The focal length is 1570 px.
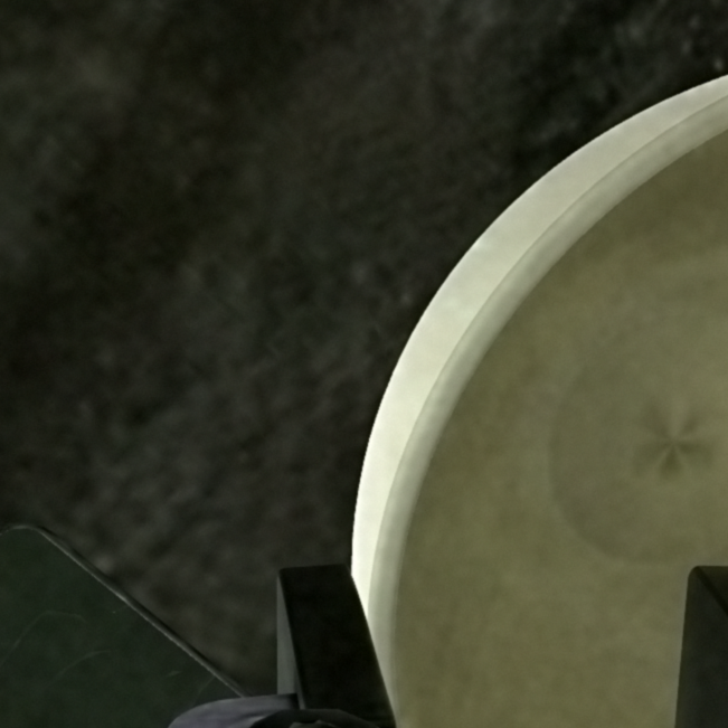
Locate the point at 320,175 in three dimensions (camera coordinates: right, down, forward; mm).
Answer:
(-7, -31, 261)

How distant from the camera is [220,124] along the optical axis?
255 millimetres

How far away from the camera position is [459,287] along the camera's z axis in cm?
21.2

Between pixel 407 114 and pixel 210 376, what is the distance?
0.054 m

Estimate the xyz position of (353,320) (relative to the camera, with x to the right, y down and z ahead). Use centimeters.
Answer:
(-0.2, -0.7, 26.9)

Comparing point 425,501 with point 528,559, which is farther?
point 528,559

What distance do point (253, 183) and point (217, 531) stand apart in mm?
61

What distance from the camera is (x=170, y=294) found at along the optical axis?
25.9 cm

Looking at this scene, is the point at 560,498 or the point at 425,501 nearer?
the point at 425,501

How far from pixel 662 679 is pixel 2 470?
126 mm

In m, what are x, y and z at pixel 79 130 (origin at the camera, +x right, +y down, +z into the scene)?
(-0.045, -0.037, 0.249)

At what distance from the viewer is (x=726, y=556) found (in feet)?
0.969

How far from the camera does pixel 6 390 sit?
256mm

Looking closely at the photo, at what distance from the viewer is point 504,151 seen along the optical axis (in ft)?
0.882

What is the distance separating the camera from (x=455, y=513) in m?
0.269

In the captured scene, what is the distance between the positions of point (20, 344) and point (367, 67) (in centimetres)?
7.2

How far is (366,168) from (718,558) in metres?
0.100

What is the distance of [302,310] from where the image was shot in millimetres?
266

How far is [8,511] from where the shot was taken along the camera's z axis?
0.261m

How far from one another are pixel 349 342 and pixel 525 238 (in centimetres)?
7.4
